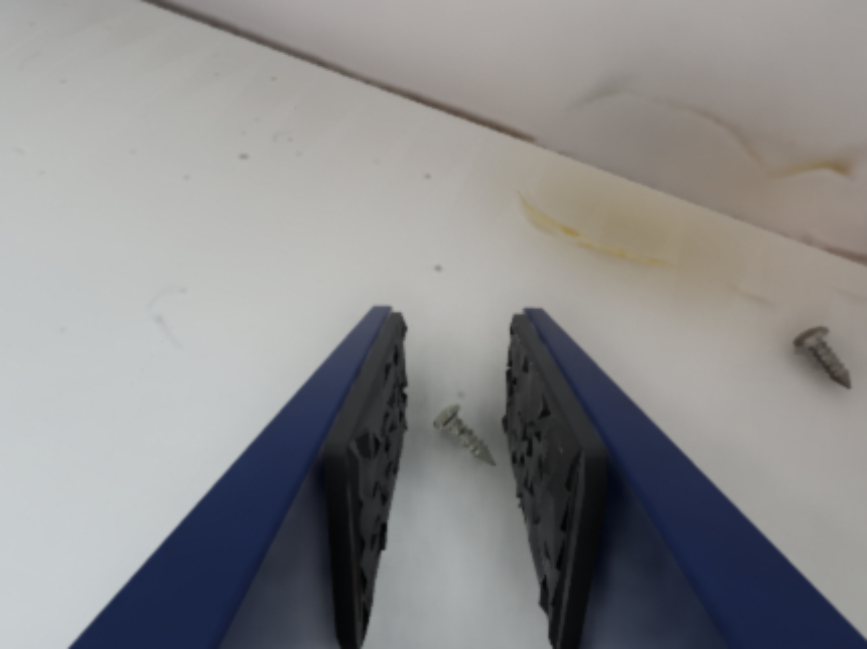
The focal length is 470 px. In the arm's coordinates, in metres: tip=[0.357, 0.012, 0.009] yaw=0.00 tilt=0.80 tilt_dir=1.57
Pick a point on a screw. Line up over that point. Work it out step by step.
Screw: at (839, 369)
Where the gripper would land: (455, 391)
Error right in the image ≈ 0.081 m
Error up in the image ≈ 0.005 m
Image right, in the arm's axes = (cos(yaw), sin(yaw)) = (cos(0.00), sin(0.00)) = (1.000, 0.000)
Image up, in the arm's axes = (-sin(yaw), cos(yaw)) = (0.000, 1.000)
Move = error right × image right + error up × image up = 0.081 × (1.000, 0.000) + 0.005 × (0.000, 1.000) = (0.081, 0.005) m
Goal = tip + move = (0.357, 0.012) + (0.081, 0.005) = (0.438, 0.017) m
Distance to move = √(0.081² + 0.005²) = 0.081 m
Lined up to begin with (within 0.02 m)? 0.081 ≥ 0.02, so no
